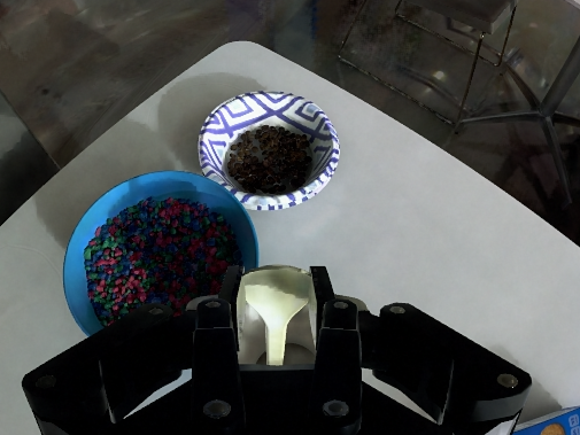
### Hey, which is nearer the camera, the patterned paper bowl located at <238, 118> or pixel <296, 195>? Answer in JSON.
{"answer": "pixel <296, 195>"}

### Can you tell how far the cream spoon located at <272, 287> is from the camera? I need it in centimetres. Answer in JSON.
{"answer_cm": 18.8}

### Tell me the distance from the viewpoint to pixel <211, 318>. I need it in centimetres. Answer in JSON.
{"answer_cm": 12.5}

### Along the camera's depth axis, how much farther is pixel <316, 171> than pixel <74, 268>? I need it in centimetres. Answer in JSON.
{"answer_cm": 9.2}

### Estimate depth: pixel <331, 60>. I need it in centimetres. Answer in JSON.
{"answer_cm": 163.2}

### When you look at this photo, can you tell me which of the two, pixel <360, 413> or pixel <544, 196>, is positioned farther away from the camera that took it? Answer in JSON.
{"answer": "pixel <544, 196>"}

